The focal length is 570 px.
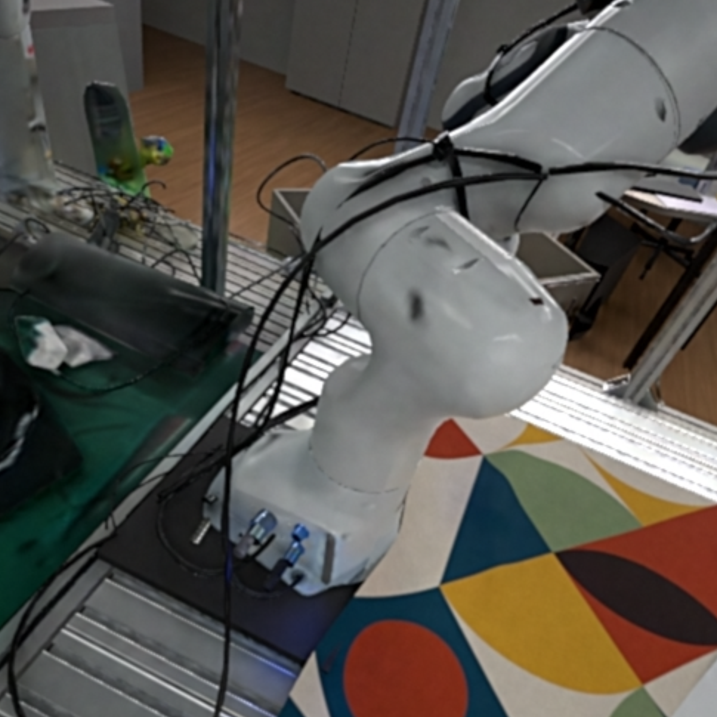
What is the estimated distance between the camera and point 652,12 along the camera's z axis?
1.265 feet

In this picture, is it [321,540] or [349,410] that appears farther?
[321,540]

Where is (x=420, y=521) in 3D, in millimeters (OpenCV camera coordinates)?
(74, 195, 666)

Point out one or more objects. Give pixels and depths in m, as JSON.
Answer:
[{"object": "tissue", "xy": [73, 337], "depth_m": 0.842}]

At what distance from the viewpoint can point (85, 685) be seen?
1.554ft

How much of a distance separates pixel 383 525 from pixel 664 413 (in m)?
0.68

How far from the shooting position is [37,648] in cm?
48.9

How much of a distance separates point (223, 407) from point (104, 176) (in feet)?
3.40

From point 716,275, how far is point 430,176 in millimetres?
618

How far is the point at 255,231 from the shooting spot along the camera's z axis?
2.74m

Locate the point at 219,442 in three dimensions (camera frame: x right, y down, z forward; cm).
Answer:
(-17.1, 10.5, 69.9)

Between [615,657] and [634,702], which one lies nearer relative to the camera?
[634,702]

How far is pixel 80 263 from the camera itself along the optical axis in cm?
87.3

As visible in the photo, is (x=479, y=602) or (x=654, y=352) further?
(x=654, y=352)

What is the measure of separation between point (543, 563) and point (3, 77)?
1129 millimetres

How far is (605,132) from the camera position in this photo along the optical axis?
1.259ft

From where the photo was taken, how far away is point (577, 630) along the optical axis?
0.61 m

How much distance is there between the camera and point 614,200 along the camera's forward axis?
40.4cm
